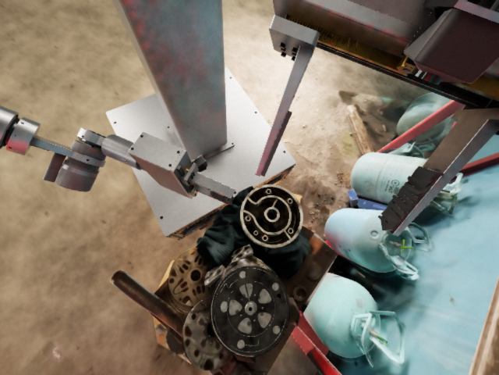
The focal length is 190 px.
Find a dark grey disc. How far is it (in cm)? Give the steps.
Location: (228, 291)
Opposite edges: (212, 310), (289, 310)
Apparent size = 289 - 212 = 77 px
Actual size ≈ 11.4 cm
Distance from the camera = focal length × actual size / apparent size = 190 × 11.4 / 77 = 28.1 cm
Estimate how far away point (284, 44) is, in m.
0.117
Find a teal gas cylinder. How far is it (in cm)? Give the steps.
Location: (340, 330)
Opposite edges: (343, 356), (375, 302)
Apparent size = √((375 - 343)² + (356 - 302)²) = 63 px
Actual size ≈ 20.7 cm
Distance from the camera = focal length × actual size / apparent size = 190 × 20.7 / 63 = 62.4 cm
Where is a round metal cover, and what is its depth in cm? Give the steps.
Location: (267, 203)
Opposite edges: (240, 216), (303, 216)
Apparent size = 303 - 240 = 63 px
Actual size ≈ 12.2 cm
Distance from the camera = focal length × actual size / apparent size = 190 × 12.2 / 63 = 36.8 cm
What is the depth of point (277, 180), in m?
0.833
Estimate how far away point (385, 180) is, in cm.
90.1
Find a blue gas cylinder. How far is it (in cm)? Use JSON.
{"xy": [365, 235], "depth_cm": 74.8}
